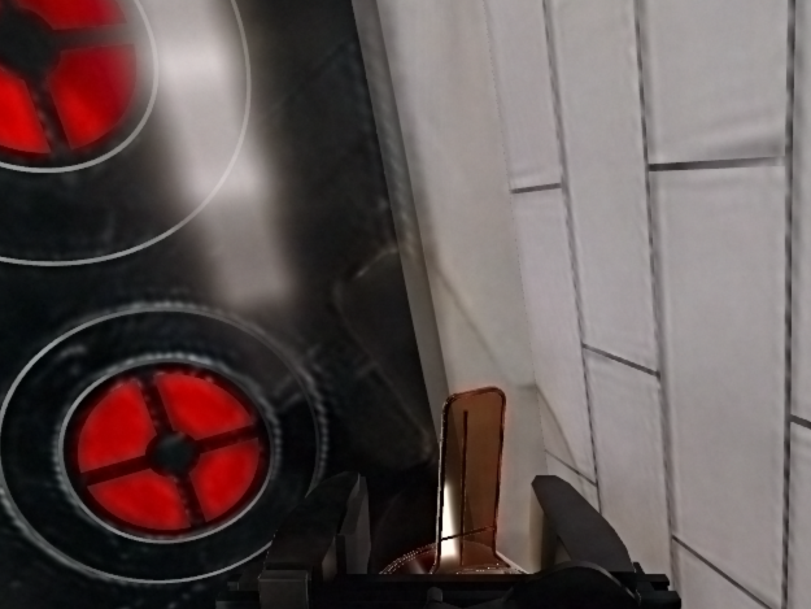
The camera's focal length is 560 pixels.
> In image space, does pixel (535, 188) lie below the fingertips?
no
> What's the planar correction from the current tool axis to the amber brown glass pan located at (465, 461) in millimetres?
right 5 millimetres and up 14 millimetres
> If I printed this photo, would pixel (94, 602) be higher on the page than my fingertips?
no
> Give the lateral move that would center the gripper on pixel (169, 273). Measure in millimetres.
left 81 millimetres
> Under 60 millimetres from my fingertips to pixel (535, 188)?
no
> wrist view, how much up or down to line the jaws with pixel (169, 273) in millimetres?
up 69 millimetres
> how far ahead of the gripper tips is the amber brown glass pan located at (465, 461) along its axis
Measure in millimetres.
6 millimetres
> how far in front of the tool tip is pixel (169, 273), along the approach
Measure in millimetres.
13 millimetres
